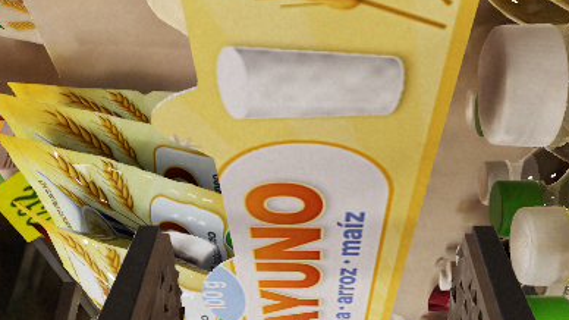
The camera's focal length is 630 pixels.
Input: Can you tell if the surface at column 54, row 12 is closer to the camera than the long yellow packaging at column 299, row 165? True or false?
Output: False
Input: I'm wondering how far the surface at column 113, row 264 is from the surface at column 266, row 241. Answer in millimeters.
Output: ~134 mm
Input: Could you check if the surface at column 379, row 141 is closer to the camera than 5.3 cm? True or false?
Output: False
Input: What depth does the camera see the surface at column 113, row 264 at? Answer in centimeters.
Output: It's roughly 25.5 cm from the lens.
